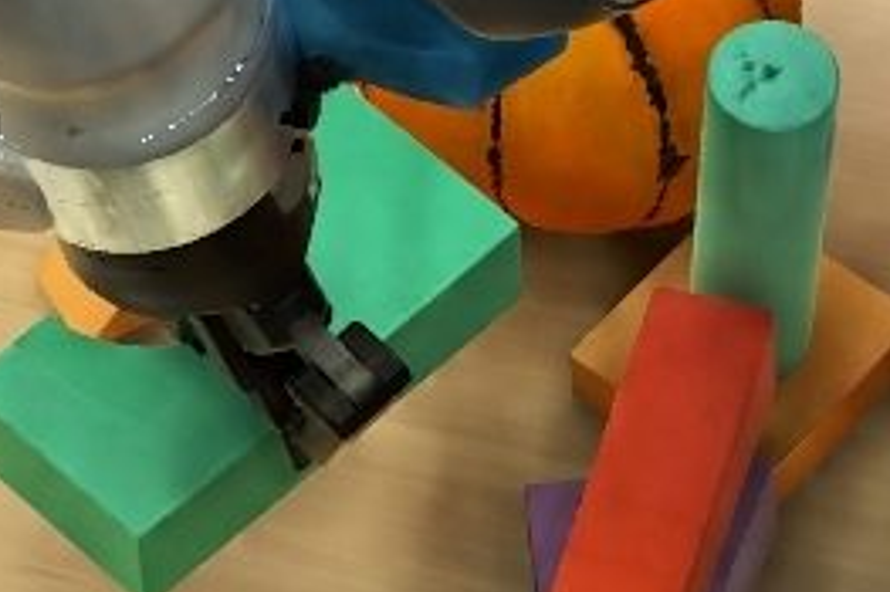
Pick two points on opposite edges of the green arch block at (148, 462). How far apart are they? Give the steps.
Physical size ≈ 8.3 cm
Edges: (24, 335), (226, 543)
Size in the image = √((226 - 24)² + (543 - 335)²) = 290 px
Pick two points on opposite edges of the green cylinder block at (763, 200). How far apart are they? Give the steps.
Physical size ≈ 3.7 cm
Edges: (697, 194), (825, 207)
Size in the image = √((825 - 697)² + (207 - 194)²) = 129 px
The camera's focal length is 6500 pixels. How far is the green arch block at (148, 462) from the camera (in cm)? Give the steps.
Depth = focal length · physical size / size in the image = 6500 · 8.3 / 290 = 186.0 cm
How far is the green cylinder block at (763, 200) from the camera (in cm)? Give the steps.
Depth = focal length · physical size / size in the image = 6500 · 3.7 / 129 = 186.4 cm
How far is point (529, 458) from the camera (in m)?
1.95
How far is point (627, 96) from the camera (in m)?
1.92
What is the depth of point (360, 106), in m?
1.90
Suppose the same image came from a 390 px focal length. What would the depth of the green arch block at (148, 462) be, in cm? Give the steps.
Depth = focal length · physical size / size in the image = 390 · 8.3 / 290 = 11.2 cm
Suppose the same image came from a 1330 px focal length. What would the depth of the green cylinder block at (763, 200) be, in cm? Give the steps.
Depth = focal length · physical size / size in the image = 1330 · 3.7 / 129 = 38.1 cm
